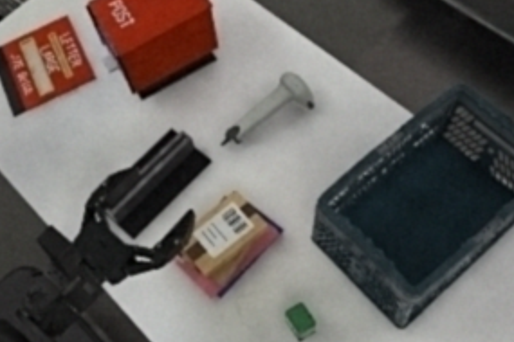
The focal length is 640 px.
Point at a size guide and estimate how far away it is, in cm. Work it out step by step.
Position in the image: (20, 78)
Edges: (1, 84), (81, 46)
Apparent size = sqrt((81 - 1)**2 + (84 - 46)**2) = 89 px
Real size ~ 18.6 cm
Distance = focal length * real size / apparent size = 640 * 18.6 / 89 = 133.8 cm
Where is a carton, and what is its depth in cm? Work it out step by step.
Position in the image: (224, 224)
Edges: (190, 258), (253, 209)
Apparent size = sqrt((253 - 190)**2 + (258 - 209)**2) = 80 px
Real size ~ 13.6 cm
Distance = focal length * real size / apparent size = 640 * 13.6 / 80 = 108.8 cm
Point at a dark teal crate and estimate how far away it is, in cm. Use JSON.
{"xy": [431, 198], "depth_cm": 108.6}
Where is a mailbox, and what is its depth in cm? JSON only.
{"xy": [141, 44], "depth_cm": 112.2}
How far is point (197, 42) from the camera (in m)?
1.196
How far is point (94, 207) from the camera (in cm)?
95.0
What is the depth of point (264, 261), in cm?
110.2
